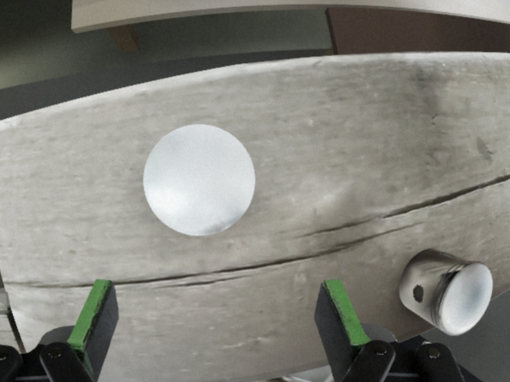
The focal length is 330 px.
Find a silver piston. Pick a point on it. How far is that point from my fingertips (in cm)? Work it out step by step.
Where the fingertips would meet: pixel (216, 283), depth: about 14.4 cm
Silver piston: pixel (189, 185), depth: about 19.6 cm
Forward = object depth - fingertip depth = 19.6 - 14.4 = 5.2 cm
Right of the fingertips: about -1.6 cm
Down from the fingertips: about -4.0 cm
Total distance = sqrt(forward^2 + right^2 + down^2) = sqrt(5.2^2 + (-1.6)^2 + (-4.0)^2) = 6.8 cm
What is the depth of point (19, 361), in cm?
7.9
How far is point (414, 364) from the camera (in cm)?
7.8
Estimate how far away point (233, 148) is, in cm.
20.2
